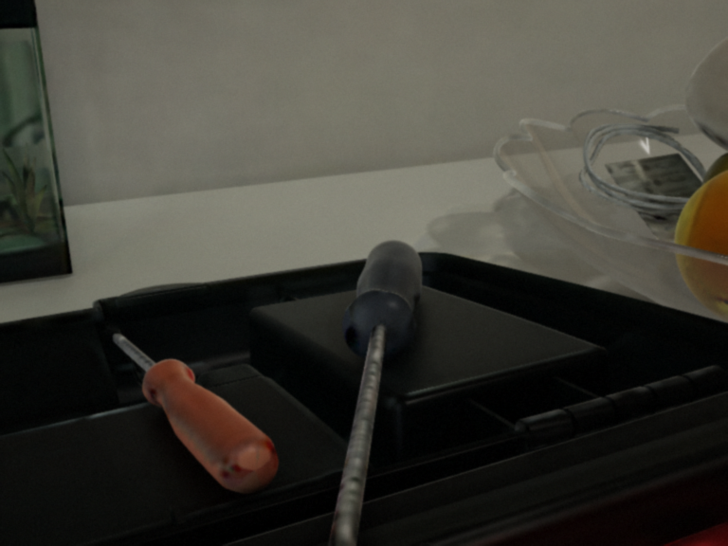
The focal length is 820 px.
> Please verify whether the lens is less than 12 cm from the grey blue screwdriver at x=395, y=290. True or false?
False.
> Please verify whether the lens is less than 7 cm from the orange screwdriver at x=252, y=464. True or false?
False.
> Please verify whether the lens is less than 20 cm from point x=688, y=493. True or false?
True.
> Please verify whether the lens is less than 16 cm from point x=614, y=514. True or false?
True.
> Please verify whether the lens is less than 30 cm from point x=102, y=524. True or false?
True.
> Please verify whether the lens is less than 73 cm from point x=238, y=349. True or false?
True.
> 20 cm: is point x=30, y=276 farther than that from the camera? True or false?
True.
